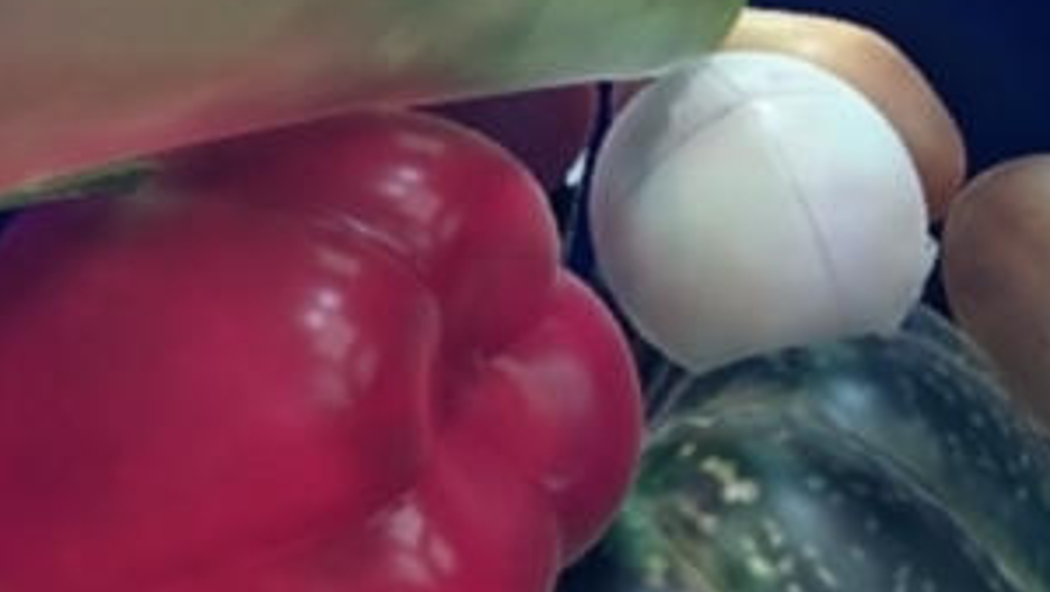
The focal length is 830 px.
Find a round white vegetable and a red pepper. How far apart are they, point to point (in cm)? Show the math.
Round white vegetable: at (708, 197), depth ≈ 12.0 cm
Red pepper: at (337, 530), depth ≈ 6.9 cm
Offset in the image plane ≈ 5.7 cm
Depth offset = 12.0 − 6.9 = 5.1 cm
Total distance = √(offset in the image plane² + depth offset²) = √(5.7² + 5.1²) = 7.6 cm
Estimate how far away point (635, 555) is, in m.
0.101
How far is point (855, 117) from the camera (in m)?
0.122
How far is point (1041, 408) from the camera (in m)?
0.142
